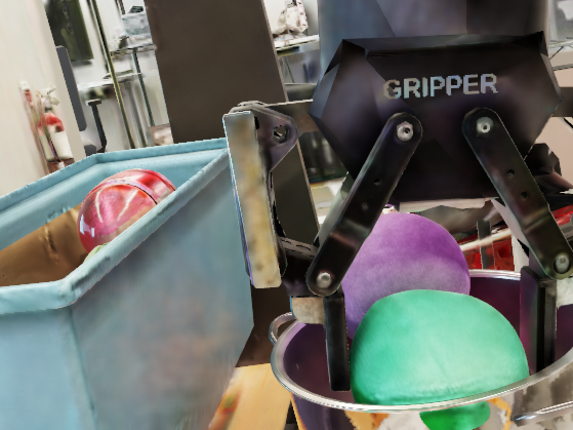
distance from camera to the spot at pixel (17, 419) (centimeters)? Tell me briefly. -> Roughly 22.7 cm from the viewpoint.
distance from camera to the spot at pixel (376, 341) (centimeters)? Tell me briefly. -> Roughly 25.2 cm from the viewpoint.
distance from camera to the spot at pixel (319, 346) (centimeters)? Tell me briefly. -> Roughly 33.5 cm from the viewpoint.
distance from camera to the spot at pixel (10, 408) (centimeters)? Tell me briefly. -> Roughly 22.6 cm from the viewpoint.
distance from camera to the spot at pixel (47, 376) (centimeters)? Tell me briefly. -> Roughly 22.1 cm from the viewpoint.
